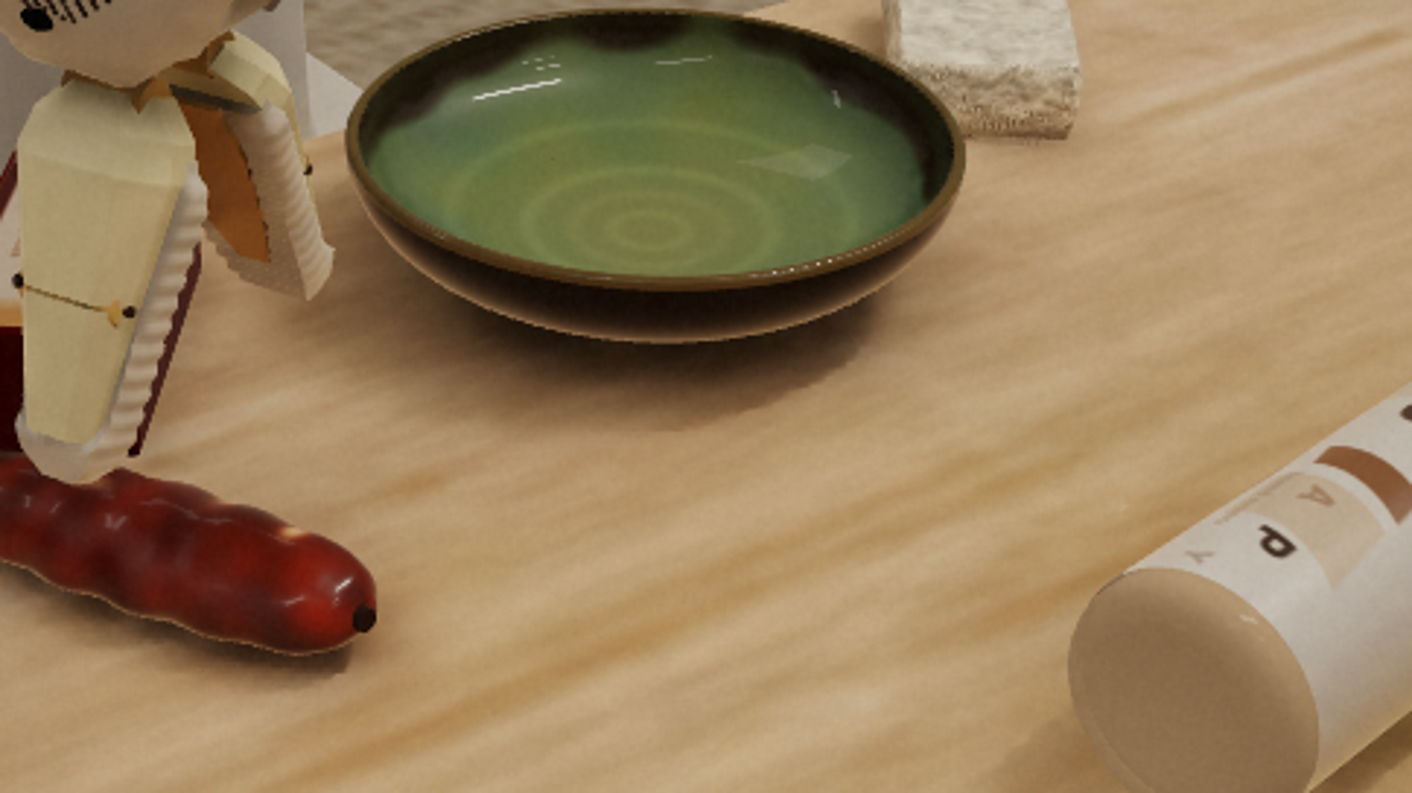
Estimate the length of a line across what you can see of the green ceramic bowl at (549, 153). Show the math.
Actual span ≈ 19.9 cm
Edges: (350, 174), (962, 174)
Span in pixels = 962 - 350 = 612 px
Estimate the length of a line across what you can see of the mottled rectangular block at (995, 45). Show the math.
Actual span ≈ 7.2 cm
Edges: (886, 41), (1076, 49)
Span in pixels = √((1076 - 886)² + (49 - 41)²) = 190 px
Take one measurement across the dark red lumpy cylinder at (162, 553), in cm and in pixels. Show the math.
Actual span ≈ 3.9 cm
Edges: (143, 617), (184, 484)
Span in pixels = √((184 - 143)² + (617 - 484)²) = 139 px
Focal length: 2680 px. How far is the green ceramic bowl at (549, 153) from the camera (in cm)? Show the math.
Depth = focal length × actual span / span in pixels = 2680 × 19.9 / 612 = 87.1 cm
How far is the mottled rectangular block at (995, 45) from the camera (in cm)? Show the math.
Depth = focal length × actual span / span in pixels = 2680 × 7.2 / 190 = 101.6 cm
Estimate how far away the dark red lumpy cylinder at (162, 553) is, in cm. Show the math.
Depth = focal length × actual span / span in pixels = 2680 × 3.9 / 139 = 75.2 cm
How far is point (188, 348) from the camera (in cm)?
84.7
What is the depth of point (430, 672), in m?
0.71
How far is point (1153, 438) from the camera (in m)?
0.81
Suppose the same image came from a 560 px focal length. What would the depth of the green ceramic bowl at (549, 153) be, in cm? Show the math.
Depth = focal length × actual span / span in pixels = 560 × 19.9 / 612 = 18.2 cm
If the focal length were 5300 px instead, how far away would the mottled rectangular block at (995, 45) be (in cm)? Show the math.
Depth = focal length × actual span / span in pixels = 5300 × 7.2 / 190 = 200.8 cm
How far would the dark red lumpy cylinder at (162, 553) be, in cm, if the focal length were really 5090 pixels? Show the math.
Depth = focal length × actual span / span in pixels = 5090 × 3.9 / 139 = 142.8 cm
